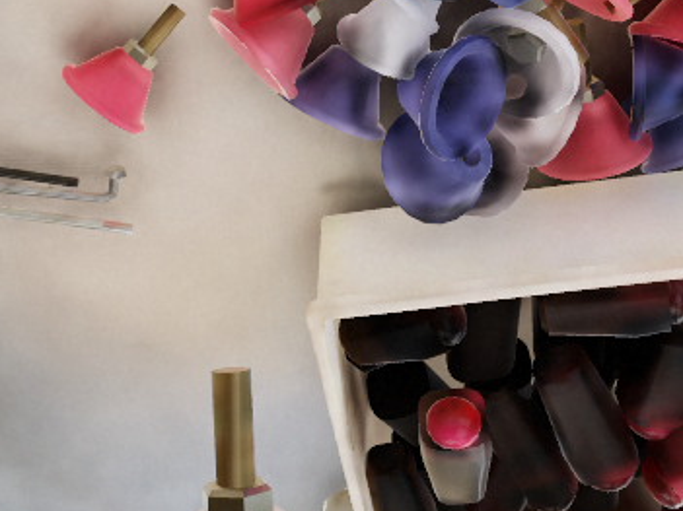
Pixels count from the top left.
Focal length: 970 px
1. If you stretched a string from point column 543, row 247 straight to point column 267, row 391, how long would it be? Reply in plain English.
The estimated distance from point column 267, row 391 to point column 543, row 247 is 109 mm.
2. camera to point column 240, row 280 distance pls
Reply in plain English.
The distance from the camera to point column 240, row 280 is 267 mm.
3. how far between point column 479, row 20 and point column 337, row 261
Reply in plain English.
A straight line from point column 479, row 20 to point column 337, row 261 would be 67 mm long.
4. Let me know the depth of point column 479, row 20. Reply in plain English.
The camera is separated from point column 479, row 20 by 195 mm.
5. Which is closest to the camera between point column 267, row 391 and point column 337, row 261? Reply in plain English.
Of point column 337, row 261 and point column 267, row 391, the one nearer the lens is point column 337, row 261.
